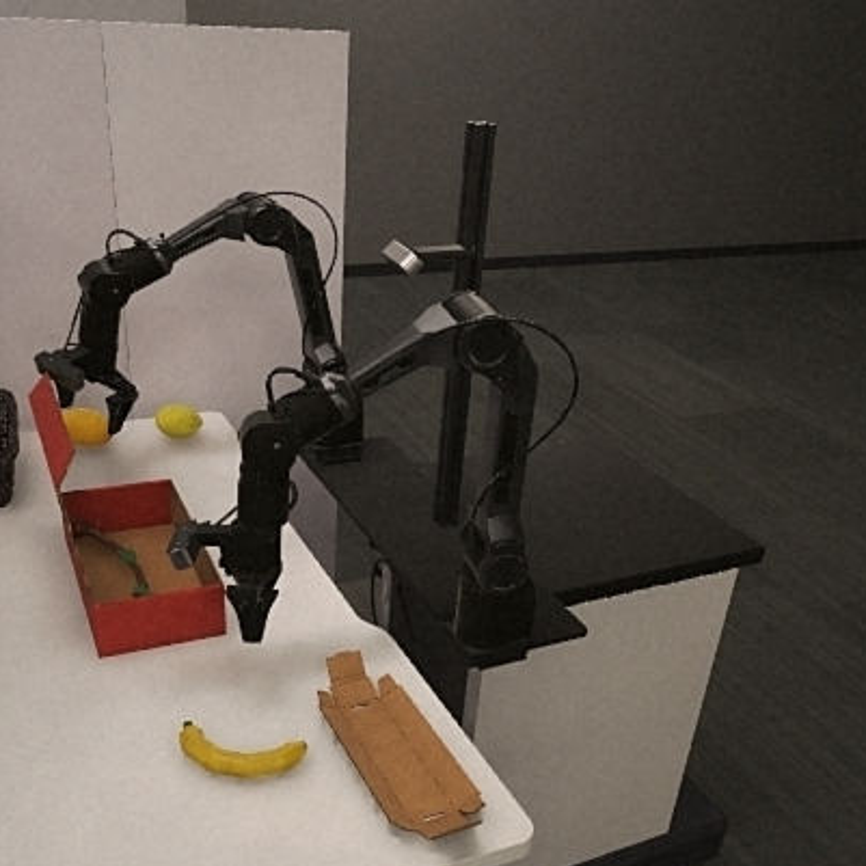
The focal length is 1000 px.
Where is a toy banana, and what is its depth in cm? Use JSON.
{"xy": [273, 761], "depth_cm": 107.8}
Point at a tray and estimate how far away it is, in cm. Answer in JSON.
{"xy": [407, 756], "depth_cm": 112.7}
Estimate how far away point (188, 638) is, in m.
1.29
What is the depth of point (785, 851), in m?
2.06
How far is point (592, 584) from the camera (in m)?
1.46
